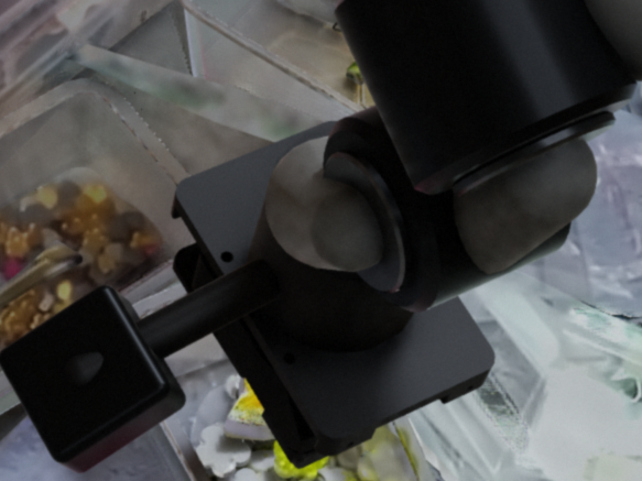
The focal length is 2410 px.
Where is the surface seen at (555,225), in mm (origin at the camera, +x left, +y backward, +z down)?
(-61, -622, -4)

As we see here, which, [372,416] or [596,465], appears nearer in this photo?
[372,416]

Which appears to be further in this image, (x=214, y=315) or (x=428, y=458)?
(x=428, y=458)

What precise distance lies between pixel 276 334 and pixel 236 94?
0.584 ft

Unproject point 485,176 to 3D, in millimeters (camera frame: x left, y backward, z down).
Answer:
(-41, -609, -16)

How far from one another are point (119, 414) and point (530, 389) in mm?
237

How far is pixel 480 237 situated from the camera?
0.641 metres

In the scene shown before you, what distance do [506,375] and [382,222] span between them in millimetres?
274

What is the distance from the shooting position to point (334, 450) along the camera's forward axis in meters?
0.749

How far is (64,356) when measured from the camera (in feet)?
2.392

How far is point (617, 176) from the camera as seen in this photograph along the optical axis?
97.8 centimetres

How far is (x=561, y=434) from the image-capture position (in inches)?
35.31

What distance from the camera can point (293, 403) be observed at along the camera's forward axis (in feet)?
2.500

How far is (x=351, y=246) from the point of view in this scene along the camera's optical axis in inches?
25.77

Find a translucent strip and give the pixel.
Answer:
(267, 115)

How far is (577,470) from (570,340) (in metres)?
0.056

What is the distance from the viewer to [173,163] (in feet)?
3.065

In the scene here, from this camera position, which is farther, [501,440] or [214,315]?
[501,440]
